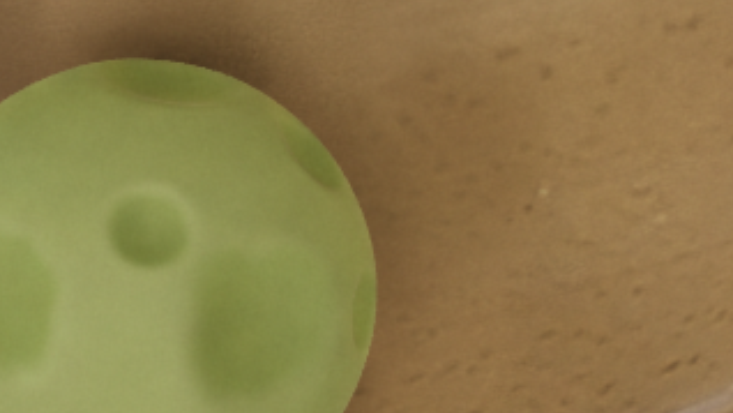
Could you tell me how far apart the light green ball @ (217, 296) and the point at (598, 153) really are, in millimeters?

Around 79mm.

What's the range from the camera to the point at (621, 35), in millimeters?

Close to 215mm.

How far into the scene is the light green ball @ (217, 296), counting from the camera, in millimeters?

Somewhere near 167mm.

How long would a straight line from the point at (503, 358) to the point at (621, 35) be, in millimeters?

58mm or so.

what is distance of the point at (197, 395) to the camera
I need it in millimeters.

I'd estimate 166mm.

